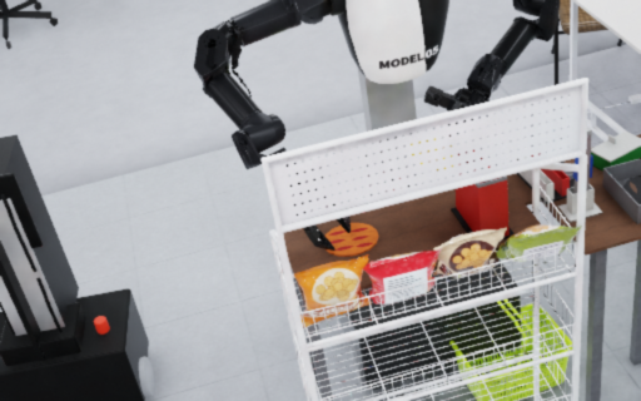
Query: Say how far the green snack bag located at <532, 233> is from the snack rack located at <580, 92>.
Result: Somewhere around 0.37 meters.
Query: From the camera, how far is the orange snack bag located at <337, 288>?
Result: I'd say 2.07 meters.
Query: I'd like the distance from the camera to the red snack bag located at <407, 263>.
Result: It's 2.08 meters away.
Query: Note to self: check how much farther pixel <276, 256> is from the camera than the snack rack located at <580, 92>.
Result: I'd say 0.36 meters.
Query: Pixel <501, 148> — depth?
Result: Maybe 1.95 meters.
Query: What distance is the green snack bag located at <532, 233> from the camera at?
Result: It's roughly 2.12 meters from the lens.
Query: How far from the camera would you say pixel <394, 356> is?
Result: Somewhere near 3.04 meters.
Query: Find the depth of pixel <249, 206>.
Result: It's about 4.17 meters away.
